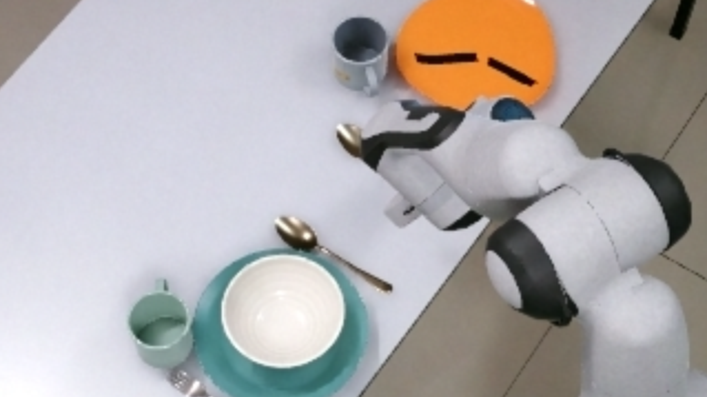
Operator: how far away is the green mug seen at (158, 313) from the camera in this shot
Measure in feet. Reply in plain English.
Robot: The green mug seen at (158, 313) has a depth from the camera of 7.6 feet.
Operator: The grey mug seen at (355, 52) less wide than 0.39 feet? (yes/no)
Robot: yes
Operator: From this photo, how wide is the white bowl? Measure in feet. Reply in plain English.
Robot: The white bowl is roughly 0.6 feet across.
